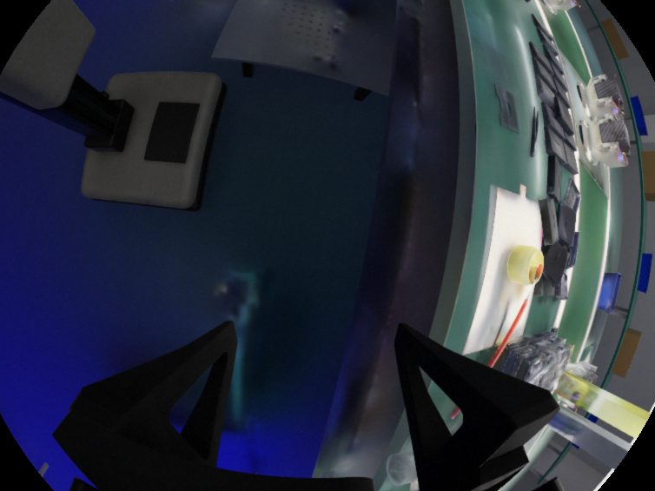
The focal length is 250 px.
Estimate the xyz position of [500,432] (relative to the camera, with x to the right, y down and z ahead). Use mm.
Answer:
(39, 42, 37)

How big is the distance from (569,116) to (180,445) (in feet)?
2.36

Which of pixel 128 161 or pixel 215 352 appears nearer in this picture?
pixel 215 352

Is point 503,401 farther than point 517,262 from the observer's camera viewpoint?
No

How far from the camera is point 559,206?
0.34 metres

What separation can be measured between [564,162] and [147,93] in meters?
1.15

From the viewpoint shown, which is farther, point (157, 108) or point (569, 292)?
point (157, 108)

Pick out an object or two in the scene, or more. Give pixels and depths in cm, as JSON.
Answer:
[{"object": "yellow cup", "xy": [519, 257], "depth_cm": 29.1}, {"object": "long yellow bar", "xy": [567, 389], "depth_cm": 30.8}, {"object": "black cover", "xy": [554, 163], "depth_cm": 31.5}]

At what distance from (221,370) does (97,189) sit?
0.90 meters

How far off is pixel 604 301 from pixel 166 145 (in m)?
1.58

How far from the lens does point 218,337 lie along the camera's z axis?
0.09 metres

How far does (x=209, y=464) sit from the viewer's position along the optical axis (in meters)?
0.06

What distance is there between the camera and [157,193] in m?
0.64

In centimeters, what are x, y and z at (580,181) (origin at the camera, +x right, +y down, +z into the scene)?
(63.0, -15.8, 38.8)

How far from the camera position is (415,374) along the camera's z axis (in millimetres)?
94

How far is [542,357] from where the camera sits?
0.28 meters

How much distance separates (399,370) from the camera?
0.10 metres

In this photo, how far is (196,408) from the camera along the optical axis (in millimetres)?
77
